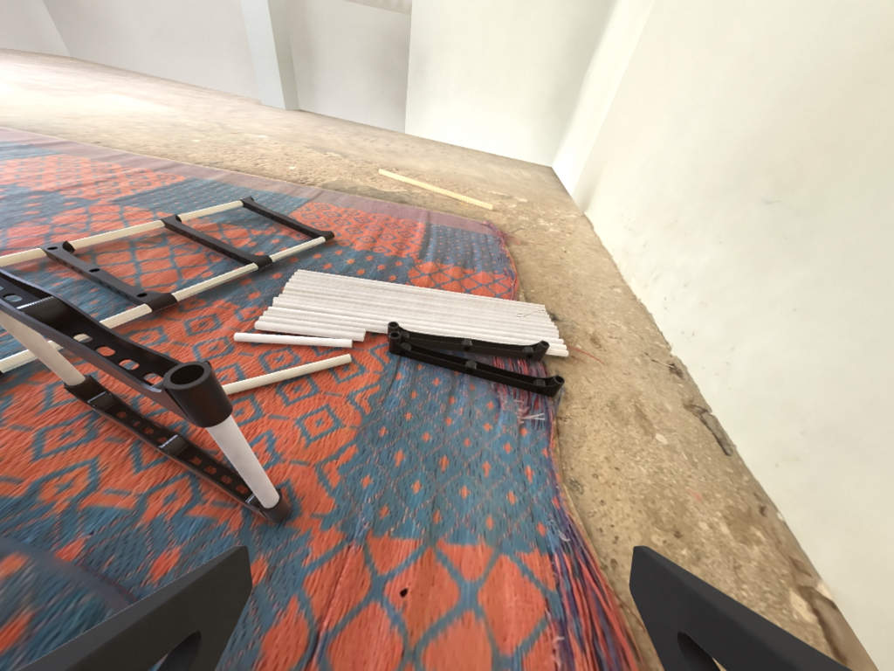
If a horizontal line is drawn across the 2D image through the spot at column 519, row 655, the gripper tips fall above it.
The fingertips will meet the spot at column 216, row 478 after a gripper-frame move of 0.245 m left, 0.126 m down and 0.205 m forward.
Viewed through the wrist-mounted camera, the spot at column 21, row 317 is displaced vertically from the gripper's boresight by 0.055 m up.
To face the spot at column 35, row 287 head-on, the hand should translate 0.282 m left and 0.074 m up.
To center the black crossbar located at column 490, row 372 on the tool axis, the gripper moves 0.074 m right and 0.061 m down.
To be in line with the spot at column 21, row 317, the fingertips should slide 0.268 m left.
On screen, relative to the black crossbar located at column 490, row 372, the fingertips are lower.
